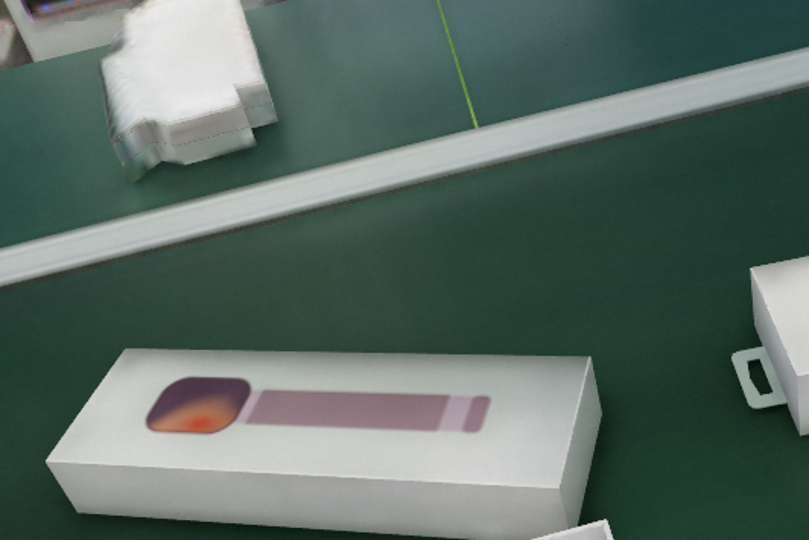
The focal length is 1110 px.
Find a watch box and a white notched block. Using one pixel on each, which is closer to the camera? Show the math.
Watch box: pixel (485, 451), depth ~ 45.3 cm
White notched block: pixel (190, 44), depth ~ 84.2 cm
Depths: 45.3 < 84.2
Closer: watch box
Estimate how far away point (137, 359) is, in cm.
54.5
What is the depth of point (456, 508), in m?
0.453
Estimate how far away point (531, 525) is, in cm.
44.9
